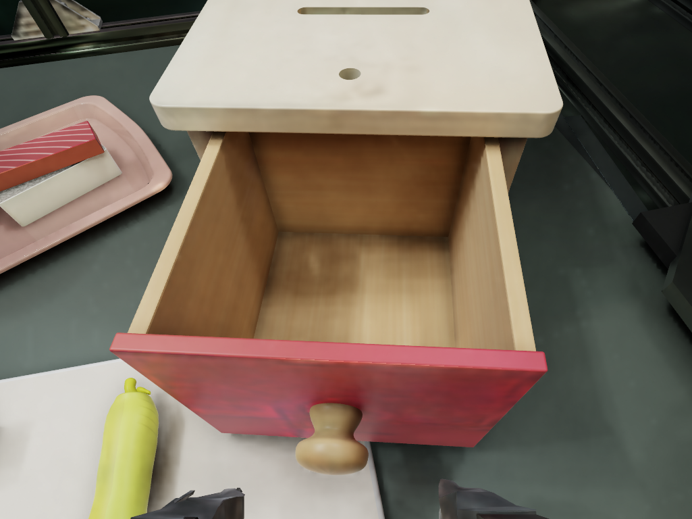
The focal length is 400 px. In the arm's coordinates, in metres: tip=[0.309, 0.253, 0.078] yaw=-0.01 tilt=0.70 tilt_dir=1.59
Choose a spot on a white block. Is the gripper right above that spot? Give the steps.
White block: pixel (42, 196)
Spot straight below the gripper: (353, 515)
Error right in the picture ~ -0.206 m
Error up in the picture ~ 0.183 m
Picture right, in the arm's axes = (cos(yaw), sin(yaw)) = (cos(-0.01), sin(-0.01)) = (1.000, -0.010)
Picture up, in the arm's axes = (-sin(yaw), cos(yaw)) = (0.010, 1.000)
Move = error right * picture right + error up * picture up = -0.206 * (1.000, -0.010) + 0.183 * (0.010, 1.000) = (-0.204, 0.185) m
New position = tip + move = (0.309, 0.253) + (-0.204, 0.185) = (0.105, 0.438) m
Length of the move = sqrt((-0.204)**2 + 0.185**2) = 0.275 m
Lined up (within 0.02 m)? 0.275 >= 0.02, so no
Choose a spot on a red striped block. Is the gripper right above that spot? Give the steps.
Red striped block: pixel (86, 141)
Spot straight below the gripper: (353, 515)
Error right in the picture ~ -0.175 m
Error up in the picture ~ 0.211 m
Picture right, in the arm's axes = (cos(yaw), sin(yaw)) = (cos(-0.01), sin(-0.01)) = (1.000, -0.010)
Picture up, in the arm's axes = (-sin(yaw), cos(yaw)) = (0.010, 1.000)
Move = error right * picture right + error up * picture up = -0.175 * (1.000, -0.010) + 0.211 * (0.010, 1.000) = (-0.173, 0.213) m
New position = tip + move = (0.309, 0.253) + (-0.173, 0.213) = (0.136, 0.466) m
Length of the move = sqrt((-0.173)**2 + 0.213**2) = 0.274 m
Lined up (within 0.02 m)? 0.274 >= 0.02, so no
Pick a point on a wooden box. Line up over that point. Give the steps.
Wooden box: pixel (311, 234)
Spot straight below the gripper: (353, 515)
Error right in the picture ~ -0.027 m
Error up in the picture ~ 0.148 m
Picture right, in the arm's axes = (cos(yaw), sin(yaw)) = (cos(-0.01), sin(-0.01)) = (1.000, -0.010)
Picture up, in the arm's axes = (-sin(yaw), cos(yaw)) = (0.010, 1.000)
Move = error right * picture right + error up * picture up = -0.027 * (1.000, -0.010) + 0.148 * (0.010, 1.000) = (-0.026, 0.148) m
New position = tip + move = (0.309, 0.253) + (-0.026, 0.148) = (0.283, 0.401) m
Length of the move = sqrt((-0.026)**2 + 0.148**2) = 0.150 m
Lined up before moving (within 0.02 m)? 0.150 >= 0.02, so no
